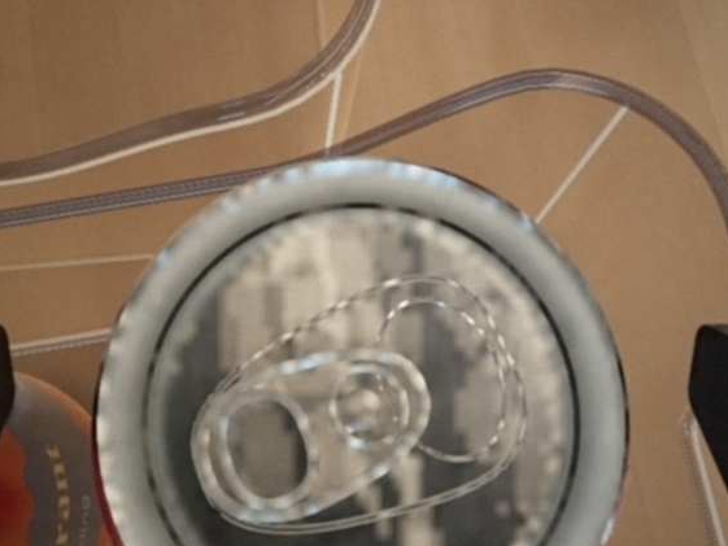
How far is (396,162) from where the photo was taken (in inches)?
3.43

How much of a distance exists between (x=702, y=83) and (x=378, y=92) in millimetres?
91

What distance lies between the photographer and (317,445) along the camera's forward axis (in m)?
0.083

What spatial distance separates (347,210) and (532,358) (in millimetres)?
26

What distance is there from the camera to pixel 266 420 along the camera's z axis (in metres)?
0.085

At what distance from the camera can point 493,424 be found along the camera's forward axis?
0.085 m

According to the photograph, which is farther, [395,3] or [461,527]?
[395,3]

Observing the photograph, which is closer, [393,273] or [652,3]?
[393,273]

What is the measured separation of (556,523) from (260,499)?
0.031m

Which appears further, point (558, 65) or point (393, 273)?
point (558, 65)

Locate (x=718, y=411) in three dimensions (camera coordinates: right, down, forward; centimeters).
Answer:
(3.9, 1.5, 8.9)

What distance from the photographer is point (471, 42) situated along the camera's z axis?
0.755ft

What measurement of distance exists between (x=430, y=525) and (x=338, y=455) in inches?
0.46

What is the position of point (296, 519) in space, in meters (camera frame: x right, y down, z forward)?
(-0.007, 0.025, 0.083)

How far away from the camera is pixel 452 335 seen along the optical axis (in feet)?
0.285

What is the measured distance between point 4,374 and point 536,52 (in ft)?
0.592

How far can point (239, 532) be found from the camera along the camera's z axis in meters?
0.082

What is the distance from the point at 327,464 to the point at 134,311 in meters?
0.026

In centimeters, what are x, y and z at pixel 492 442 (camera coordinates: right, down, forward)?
(1.3, 1.8, 8.4)

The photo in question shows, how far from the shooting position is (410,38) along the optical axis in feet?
0.756

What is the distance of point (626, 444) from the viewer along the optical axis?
81 mm
